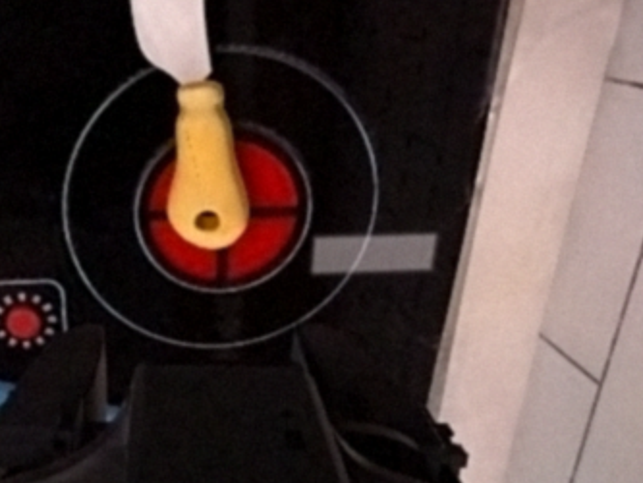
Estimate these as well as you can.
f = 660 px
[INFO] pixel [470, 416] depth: 29 cm.
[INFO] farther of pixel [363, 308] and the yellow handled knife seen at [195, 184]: Pixel [363, 308].
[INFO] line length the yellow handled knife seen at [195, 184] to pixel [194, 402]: 12 cm.
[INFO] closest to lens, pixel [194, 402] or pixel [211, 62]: Pixel [194, 402].
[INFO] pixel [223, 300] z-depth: 24 cm.
